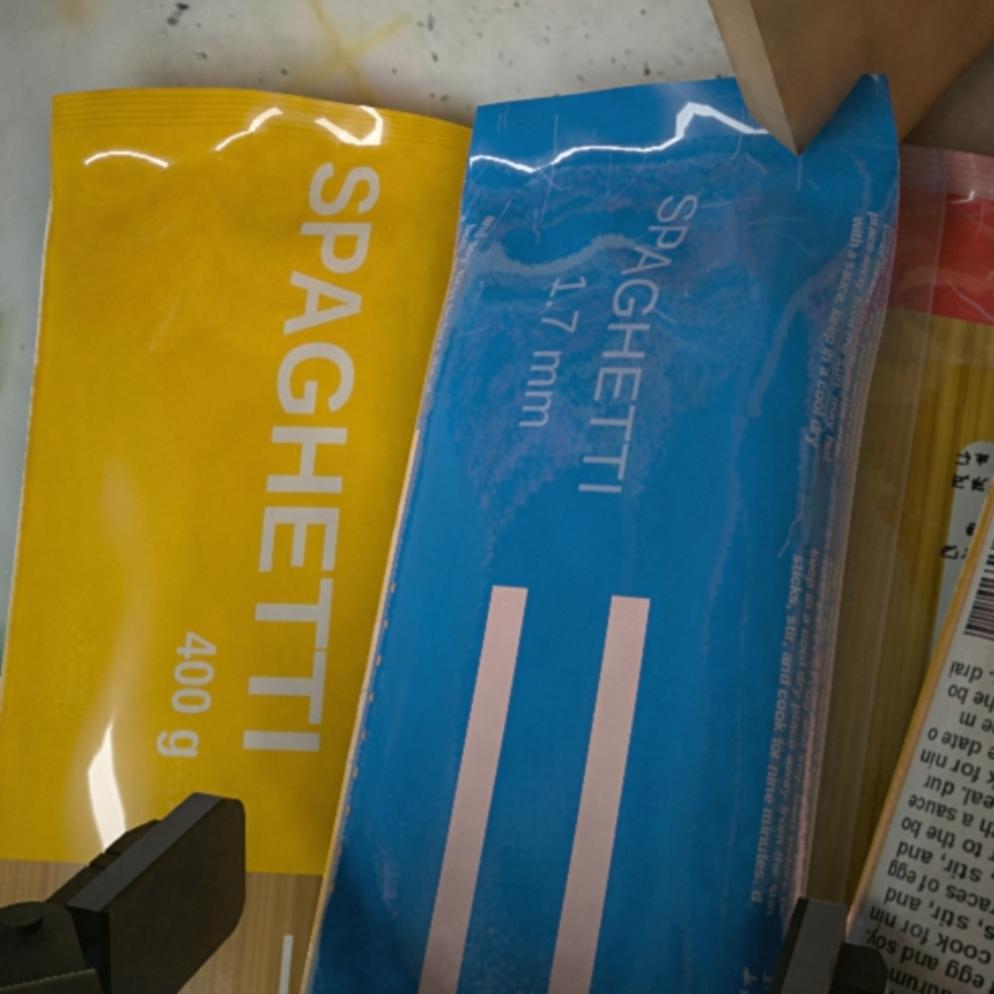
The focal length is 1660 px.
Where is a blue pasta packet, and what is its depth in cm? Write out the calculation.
Pixel: (549, 529)
Edge pixels: (398, 506), (844, 568)
Span in pixels = √((844 − 398)² + (568 − 506)²) = 450 px
Physical span ≈ 7.1 cm
Depth = focal length × physical span / span in pixels = 1660 × 7.1 / 450 = 26.2 cm
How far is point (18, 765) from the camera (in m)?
0.292
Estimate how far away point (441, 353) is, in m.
0.275
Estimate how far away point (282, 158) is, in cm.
31.6
